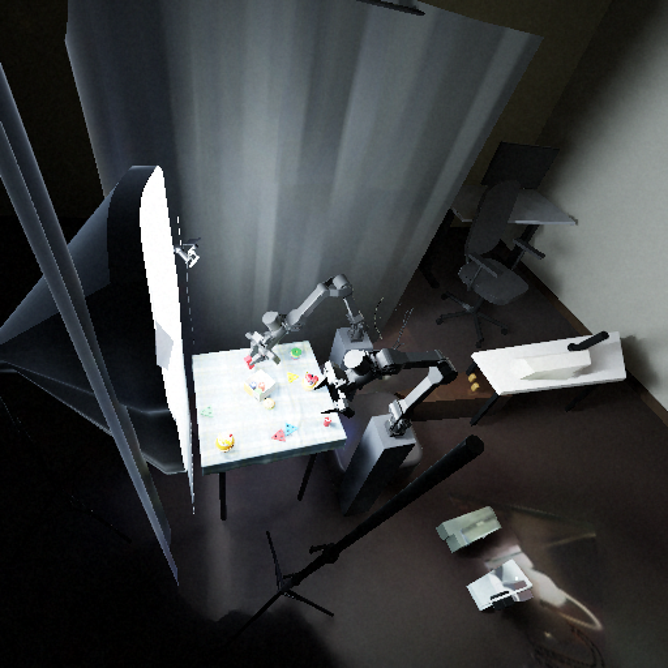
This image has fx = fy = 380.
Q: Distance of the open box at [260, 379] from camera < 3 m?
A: Yes.
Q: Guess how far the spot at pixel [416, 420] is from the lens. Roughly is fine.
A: Roughly 2.5 m.
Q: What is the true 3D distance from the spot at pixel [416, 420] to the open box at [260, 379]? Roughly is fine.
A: Around 1.3 m, point to point.
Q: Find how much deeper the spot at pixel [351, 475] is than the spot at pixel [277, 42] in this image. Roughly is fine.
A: The gap is 0.6 m.
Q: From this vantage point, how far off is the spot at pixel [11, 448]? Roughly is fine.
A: 1.9 m from the camera.
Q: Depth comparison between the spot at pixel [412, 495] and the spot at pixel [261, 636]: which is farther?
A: It's the spot at pixel [261, 636].
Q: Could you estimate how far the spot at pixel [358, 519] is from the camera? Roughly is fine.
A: Close to 2.0 m.
